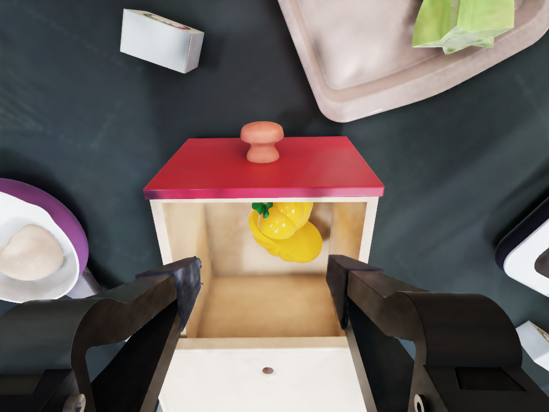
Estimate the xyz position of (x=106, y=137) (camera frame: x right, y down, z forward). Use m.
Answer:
(-0.125, -0.052, 0.237)

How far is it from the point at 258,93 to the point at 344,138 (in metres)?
0.068

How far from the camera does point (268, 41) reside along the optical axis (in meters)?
0.205

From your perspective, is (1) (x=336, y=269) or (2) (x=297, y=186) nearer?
(1) (x=336, y=269)

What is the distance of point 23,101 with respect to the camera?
22.4cm

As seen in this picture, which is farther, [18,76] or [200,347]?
[18,76]

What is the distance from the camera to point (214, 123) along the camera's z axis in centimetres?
23.1

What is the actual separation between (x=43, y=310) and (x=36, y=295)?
27.2 cm

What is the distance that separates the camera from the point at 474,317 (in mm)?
65

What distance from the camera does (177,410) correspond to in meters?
0.221

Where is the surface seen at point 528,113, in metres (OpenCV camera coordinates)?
(0.183, -0.066, 0.228)

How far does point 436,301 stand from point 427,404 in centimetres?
2.0

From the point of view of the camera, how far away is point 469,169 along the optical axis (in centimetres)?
24.9

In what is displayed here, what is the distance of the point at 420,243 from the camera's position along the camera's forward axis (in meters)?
0.285

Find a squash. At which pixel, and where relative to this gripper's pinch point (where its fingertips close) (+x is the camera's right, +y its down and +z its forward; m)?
(283,237), offset (0.010, -0.010, 0.057)

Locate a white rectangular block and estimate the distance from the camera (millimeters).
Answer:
[141,30], 169 millimeters

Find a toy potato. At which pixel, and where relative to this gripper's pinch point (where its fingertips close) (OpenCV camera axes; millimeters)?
[34,243], offset (-193, 1, 119)

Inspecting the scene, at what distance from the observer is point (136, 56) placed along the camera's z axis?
0.176 metres

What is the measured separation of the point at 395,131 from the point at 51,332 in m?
0.232

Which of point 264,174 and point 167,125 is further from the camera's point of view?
point 167,125
